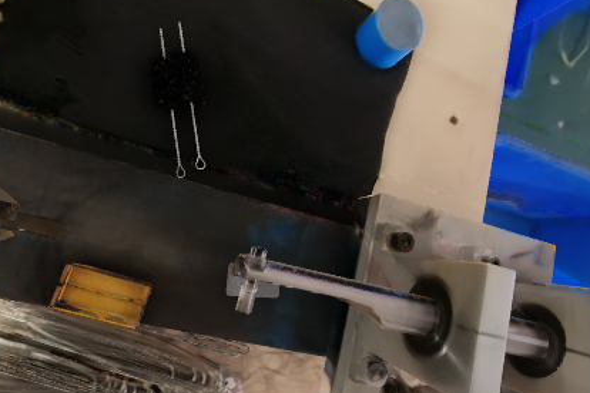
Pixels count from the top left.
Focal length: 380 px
### the small yellow trough, width
Give it in centimeters. Roughly is fine.
That'd be about 3 cm.

### Straight-line distance, the small yellow trough at (123, 292) to the spindle at (425, 309)? Give it in centimeters. Roughly is fine.
I get 18 cm.

### Say the depth of the short blue cylinder. Give it in centimeters. Roughly is fine.
Around 34 cm.

### Please tell me how long the small yellow trough is. Give it in centimeters. Roughly is fine.
around 5 cm

### Depth reading at the small yellow trough? Give it in centimeters. Roughly is fine.
Somewhere near 25 cm.

